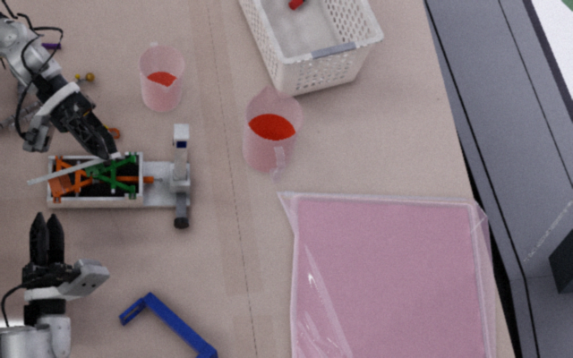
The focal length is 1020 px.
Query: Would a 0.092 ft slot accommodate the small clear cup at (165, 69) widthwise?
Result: No.
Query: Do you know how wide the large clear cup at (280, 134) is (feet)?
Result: 0.3 ft.
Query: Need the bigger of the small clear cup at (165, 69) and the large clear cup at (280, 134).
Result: The large clear cup.
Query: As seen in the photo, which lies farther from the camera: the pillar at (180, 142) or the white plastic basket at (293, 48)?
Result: The white plastic basket.
